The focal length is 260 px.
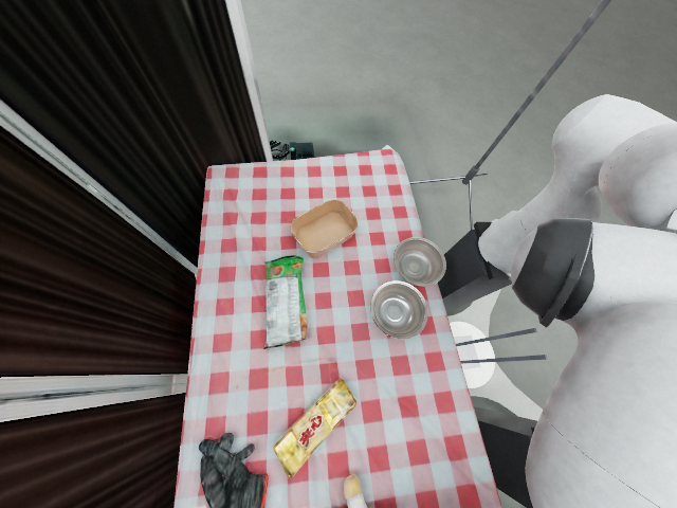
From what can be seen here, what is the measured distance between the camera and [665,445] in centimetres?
13.3

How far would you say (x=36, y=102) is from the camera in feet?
1.533

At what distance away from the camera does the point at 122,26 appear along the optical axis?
0.459 metres

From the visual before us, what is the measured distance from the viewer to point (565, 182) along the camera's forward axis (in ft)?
1.512

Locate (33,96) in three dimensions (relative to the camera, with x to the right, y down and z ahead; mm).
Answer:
(-547, -282, 459)

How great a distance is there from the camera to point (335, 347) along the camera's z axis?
1.911 feet

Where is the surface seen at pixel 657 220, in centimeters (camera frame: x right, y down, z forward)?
(28.4, -3.0, 22.8)

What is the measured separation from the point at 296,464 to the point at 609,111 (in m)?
0.762

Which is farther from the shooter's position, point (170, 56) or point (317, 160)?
point (317, 160)

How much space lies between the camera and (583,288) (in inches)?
8.29

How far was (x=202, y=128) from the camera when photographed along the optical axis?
0.673 m

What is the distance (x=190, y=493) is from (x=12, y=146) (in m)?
0.726

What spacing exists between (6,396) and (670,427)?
0.607 meters

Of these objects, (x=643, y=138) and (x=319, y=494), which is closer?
(x=643, y=138)

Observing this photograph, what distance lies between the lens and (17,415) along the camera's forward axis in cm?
31.9

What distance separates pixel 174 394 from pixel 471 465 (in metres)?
0.714

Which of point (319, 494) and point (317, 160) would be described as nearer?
point (319, 494)
